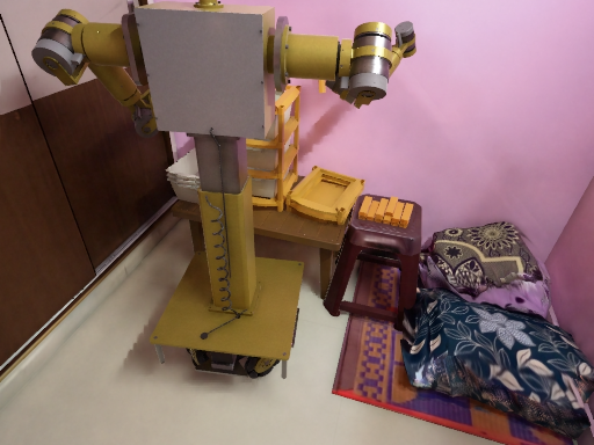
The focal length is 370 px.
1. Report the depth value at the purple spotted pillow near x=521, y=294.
The depth of the purple spotted pillow near x=521, y=294 is 1.67m.
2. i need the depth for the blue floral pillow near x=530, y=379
The distance between the lens and the blue floral pillow near x=530, y=379 is 1.33m.
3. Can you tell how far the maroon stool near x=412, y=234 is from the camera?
The distance from the camera to the maroon stool near x=412, y=234 is 1.53m.
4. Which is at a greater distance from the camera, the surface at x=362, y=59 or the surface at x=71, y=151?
Out of the surface at x=362, y=59 and the surface at x=71, y=151, the one further from the camera is the surface at x=71, y=151.
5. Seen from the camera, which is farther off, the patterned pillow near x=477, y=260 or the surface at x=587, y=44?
Of the patterned pillow near x=477, y=260 and the surface at x=587, y=44, the one with the larger depth is the patterned pillow near x=477, y=260.
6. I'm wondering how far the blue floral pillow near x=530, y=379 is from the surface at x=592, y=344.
Going straight from the surface at x=592, y=344 to the blue floral pillow near x=530, y=379 covers 0.30m.
